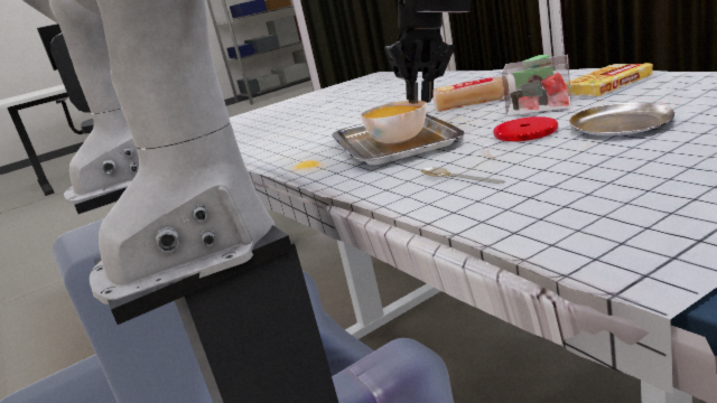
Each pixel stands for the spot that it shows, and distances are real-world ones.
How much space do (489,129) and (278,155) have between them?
39.9 centimetres

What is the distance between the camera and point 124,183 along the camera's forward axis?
104.7 cm

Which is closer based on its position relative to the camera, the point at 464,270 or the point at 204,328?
the point at 464,270

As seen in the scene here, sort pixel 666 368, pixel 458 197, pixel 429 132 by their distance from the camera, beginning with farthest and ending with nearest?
pixel 429 132 → pixel 458 197 → pixel 666 368

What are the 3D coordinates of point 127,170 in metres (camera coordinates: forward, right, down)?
(1.046, -0.431, -0.057)

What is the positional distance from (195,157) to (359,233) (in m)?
0.24

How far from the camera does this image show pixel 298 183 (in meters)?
0.89

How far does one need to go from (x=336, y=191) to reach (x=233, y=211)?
0.22m

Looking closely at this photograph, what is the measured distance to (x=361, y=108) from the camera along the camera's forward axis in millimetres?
1341

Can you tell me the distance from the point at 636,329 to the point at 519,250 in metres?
0.14

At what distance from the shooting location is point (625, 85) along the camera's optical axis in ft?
3.37

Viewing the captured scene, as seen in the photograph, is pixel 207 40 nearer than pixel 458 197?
Yes

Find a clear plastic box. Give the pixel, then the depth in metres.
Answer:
(525, 99), 0.978 metres

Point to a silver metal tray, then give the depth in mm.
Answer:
[355, 144], 1029 mm

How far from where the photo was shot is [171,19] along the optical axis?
0.55 meters

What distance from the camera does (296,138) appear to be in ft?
3.88

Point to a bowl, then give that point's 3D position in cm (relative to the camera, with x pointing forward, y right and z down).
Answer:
(411, 123), at (93.8, 8.9, -13.0)

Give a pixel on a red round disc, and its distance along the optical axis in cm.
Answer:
(519, 133), 84.7 cm

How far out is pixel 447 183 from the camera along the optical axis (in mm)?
755

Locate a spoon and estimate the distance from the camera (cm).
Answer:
(437,172), 79.5 cm

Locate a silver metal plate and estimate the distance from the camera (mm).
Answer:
[613,124], 827 mm

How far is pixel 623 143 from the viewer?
0.75 m

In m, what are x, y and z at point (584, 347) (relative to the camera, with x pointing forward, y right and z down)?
(0.484, 0.195, 0.126)
